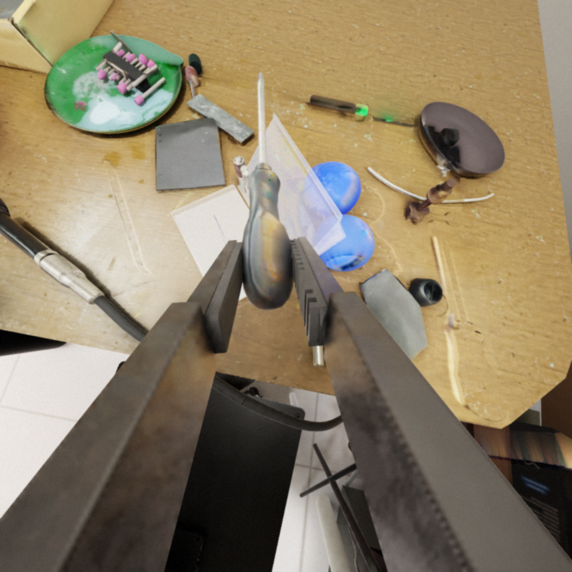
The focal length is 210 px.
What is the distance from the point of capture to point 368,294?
179 mm

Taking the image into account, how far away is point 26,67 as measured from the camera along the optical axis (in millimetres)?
214

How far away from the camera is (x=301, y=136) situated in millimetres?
216

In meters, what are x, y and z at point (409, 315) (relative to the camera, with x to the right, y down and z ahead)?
(0.102, 0.025, 0.173)

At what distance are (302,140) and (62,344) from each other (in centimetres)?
116.4

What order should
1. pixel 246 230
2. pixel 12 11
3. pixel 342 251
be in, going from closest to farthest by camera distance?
pixel 246 230 → pixel 342 251 → pixel 12 11

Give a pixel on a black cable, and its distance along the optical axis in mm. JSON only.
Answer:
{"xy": [238, 397], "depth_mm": 152}

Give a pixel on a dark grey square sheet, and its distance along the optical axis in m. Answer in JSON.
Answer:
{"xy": [198, 160], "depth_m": 0.197}

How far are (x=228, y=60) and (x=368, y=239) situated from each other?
0.264m

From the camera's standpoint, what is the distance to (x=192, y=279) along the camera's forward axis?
0.585 ft

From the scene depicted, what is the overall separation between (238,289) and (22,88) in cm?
35.4

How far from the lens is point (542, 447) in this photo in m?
0.410

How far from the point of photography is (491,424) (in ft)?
0.537

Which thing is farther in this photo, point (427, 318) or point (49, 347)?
point (49, 347)

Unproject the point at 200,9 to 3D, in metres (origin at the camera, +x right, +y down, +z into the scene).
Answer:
(-0.103, -0.331, 0.250)

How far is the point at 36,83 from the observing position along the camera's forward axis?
21.6cm

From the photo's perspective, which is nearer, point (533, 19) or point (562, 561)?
point (562, 561)

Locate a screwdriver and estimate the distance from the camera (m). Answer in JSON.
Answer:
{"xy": [271, 243], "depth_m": 0.080}

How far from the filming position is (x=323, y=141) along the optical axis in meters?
0.216

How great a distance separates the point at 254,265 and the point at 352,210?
0.157 metres

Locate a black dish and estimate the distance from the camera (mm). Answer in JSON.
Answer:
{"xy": [476, 159], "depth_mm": 216}
